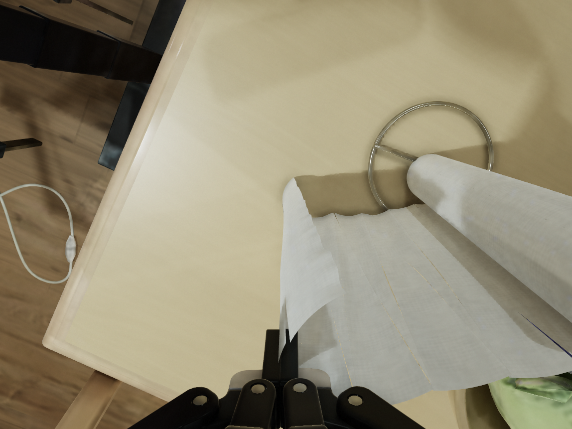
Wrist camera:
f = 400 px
Quick one: depth of the white paper towel roll at <533, 248>?
It's about 16.6 centimeters away.
I'd like to know the distance between the metal paper towel holder at <395, 119> and the white paper towel roll at <533, 248>.
It comes to 25.2 centimeters.
Please report the distance between the lens and the metal paper towel holder at <395, 119>.
That's 39.4 centimeters.
What's the range from the camera to the surface at <236, 98>?
Roughly 39.9 centimeters.
Depth to the surface at <371, 331>, please.
Roughly 20.9 centimeters.
